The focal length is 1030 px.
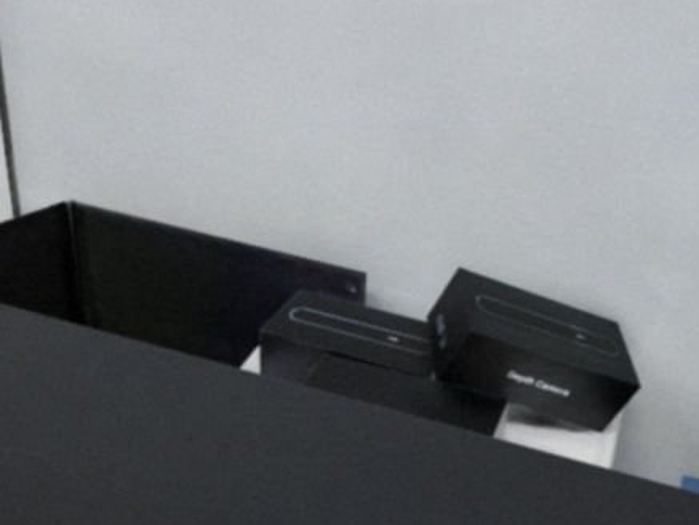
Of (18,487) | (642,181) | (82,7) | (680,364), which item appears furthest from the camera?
(82,7)

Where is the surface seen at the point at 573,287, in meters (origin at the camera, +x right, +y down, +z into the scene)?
(0.251, 0.028, 1.164)

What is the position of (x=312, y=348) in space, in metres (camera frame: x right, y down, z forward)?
(-0.040, 0.092, 1.115)

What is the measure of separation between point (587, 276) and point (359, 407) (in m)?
0.442

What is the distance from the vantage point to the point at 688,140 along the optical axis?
1.038 metres

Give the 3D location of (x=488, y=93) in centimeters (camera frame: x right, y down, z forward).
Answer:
(14.9, -18.1, 110.7)

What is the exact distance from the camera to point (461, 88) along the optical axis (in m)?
1.118

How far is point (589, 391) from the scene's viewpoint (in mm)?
1077

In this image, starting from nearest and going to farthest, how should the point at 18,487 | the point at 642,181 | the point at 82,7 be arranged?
the point at 18,487 → the point at 642,181 → the point at 82,7

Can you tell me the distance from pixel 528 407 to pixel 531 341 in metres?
0.081

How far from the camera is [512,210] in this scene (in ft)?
3.788

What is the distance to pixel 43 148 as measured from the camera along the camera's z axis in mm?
1419

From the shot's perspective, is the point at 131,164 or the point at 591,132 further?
the point at 131,164

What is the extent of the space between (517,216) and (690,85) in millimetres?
238

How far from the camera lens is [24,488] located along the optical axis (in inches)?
27.98

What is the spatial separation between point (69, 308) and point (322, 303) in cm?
47.0

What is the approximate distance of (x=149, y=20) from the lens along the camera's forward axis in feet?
4.109

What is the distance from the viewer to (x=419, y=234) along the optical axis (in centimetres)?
122.0

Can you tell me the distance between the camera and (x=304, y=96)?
1.206m

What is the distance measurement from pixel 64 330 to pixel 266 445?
237 millimetres

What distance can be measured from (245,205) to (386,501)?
0.665 metres

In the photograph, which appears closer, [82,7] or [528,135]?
[528,135]

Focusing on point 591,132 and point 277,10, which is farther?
point 277,10
